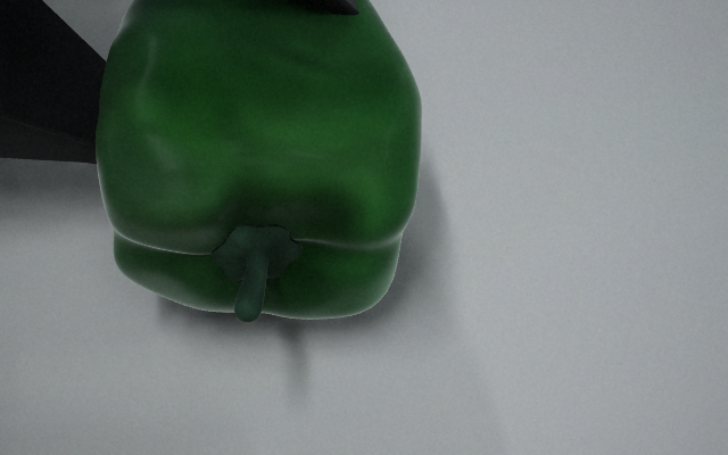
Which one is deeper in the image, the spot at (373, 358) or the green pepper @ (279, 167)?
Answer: the spot at (373, 358)
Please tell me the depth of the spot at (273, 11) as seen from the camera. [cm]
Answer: approximately 24.8 centimeters
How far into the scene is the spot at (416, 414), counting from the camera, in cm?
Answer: approximately 26.0 centimeters
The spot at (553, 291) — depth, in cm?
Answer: approximately 28.4 centimeters
